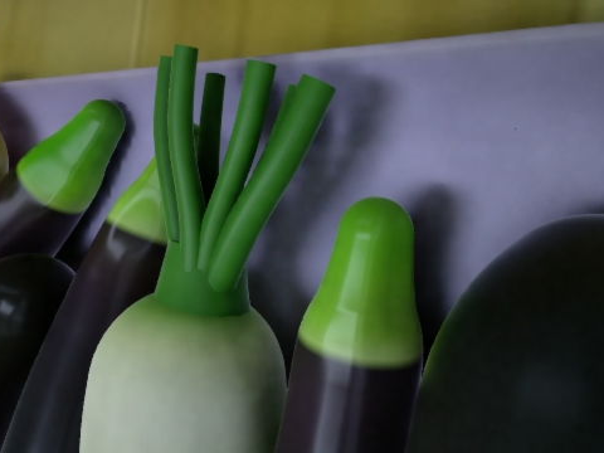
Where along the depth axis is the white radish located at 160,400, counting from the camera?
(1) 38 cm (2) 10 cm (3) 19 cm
(2) 10 cm
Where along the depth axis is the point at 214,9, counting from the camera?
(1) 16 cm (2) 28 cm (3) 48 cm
(1) 16 cm
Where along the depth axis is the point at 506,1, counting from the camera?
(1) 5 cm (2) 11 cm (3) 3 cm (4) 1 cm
(2) 11 cm
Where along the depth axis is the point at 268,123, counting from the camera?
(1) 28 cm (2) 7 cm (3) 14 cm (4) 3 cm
(3) 14 cm
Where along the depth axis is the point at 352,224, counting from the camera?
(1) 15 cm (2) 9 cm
(2) 9 cm
